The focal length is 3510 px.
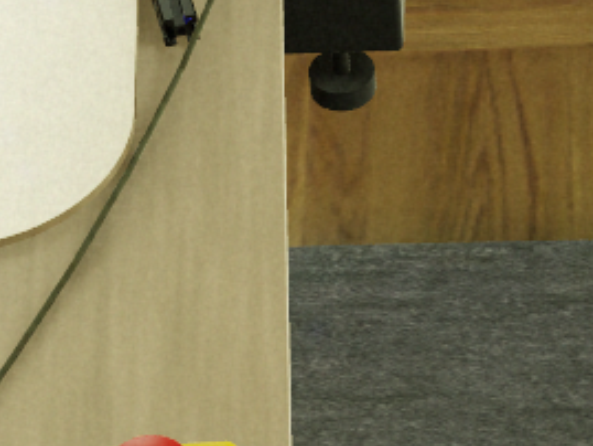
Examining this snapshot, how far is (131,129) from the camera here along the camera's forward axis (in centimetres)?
191.7

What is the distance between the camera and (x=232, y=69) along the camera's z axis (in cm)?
195.4

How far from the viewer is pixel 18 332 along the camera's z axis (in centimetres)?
182.6

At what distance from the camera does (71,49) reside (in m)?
1.965

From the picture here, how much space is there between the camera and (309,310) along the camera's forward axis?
2903mm

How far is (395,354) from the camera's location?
2.861 meters

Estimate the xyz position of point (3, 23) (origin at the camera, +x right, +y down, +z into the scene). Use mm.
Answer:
(-166, -113, 1985)

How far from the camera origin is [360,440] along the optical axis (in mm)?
2800

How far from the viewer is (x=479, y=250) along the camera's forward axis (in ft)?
9.632

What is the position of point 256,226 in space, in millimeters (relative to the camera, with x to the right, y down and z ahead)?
(-21, 2, 1868)

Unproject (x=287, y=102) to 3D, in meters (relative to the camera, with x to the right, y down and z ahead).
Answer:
(-0.008, -0.106, 3.087)

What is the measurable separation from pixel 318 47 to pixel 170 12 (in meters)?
0.130

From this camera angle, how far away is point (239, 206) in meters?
1.879
